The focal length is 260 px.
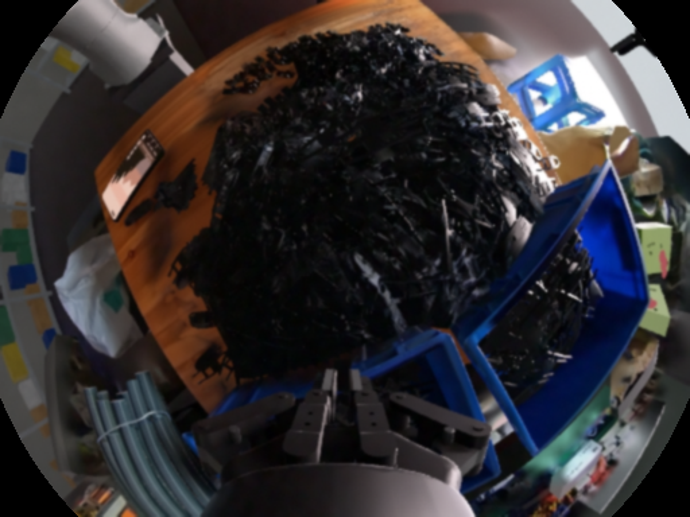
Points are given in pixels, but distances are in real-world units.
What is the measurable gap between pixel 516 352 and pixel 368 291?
262mm

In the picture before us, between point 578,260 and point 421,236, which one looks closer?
point 421,236

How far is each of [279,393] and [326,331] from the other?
0.533ft

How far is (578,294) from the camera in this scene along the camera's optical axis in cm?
31.4

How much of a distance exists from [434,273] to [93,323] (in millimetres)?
864

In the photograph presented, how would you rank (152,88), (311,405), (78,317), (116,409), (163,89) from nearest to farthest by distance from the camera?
1. (311,405)
2. (116,409)
3. (152,88)
4. (163,89)
5. (78,317)

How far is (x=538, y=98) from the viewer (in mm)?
1017

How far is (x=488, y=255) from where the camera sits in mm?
253

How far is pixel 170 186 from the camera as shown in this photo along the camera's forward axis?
32.3cm

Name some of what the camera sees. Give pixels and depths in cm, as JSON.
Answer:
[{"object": "blue bin", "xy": [630, 279], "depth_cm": 24.3}]

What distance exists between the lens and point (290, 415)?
0.114m

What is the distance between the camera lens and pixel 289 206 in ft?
0.912

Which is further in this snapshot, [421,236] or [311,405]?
[421,236]

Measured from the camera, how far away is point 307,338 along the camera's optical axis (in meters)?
0.283

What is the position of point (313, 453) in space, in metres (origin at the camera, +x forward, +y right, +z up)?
(0.065, -0.010, -0.062)

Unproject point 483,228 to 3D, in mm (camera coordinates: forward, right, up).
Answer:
(258, 155, 34)

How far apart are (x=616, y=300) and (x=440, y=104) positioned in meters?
0.489

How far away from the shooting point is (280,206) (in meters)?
0.278
